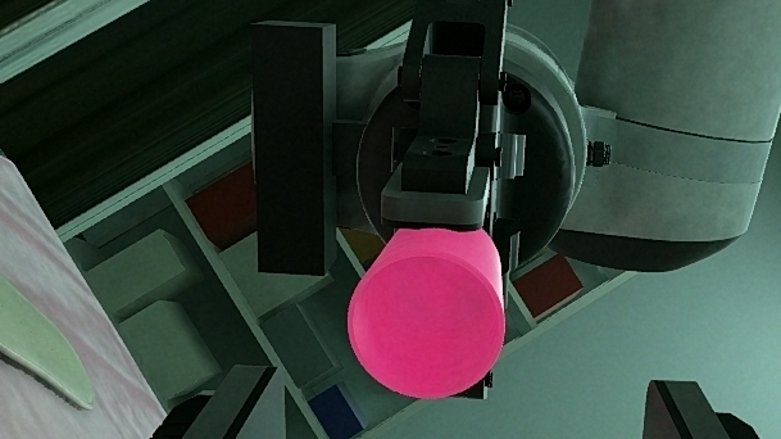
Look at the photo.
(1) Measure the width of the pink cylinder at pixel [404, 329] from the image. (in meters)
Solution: The pink cylinder at pixel [404, 329]: about 0.031 meters.
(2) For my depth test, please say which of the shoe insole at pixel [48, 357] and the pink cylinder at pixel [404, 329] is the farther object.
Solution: The shoe insole sits farther back.
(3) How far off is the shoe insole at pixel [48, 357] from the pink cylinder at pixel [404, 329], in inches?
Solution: I'd say 22.5 inches.
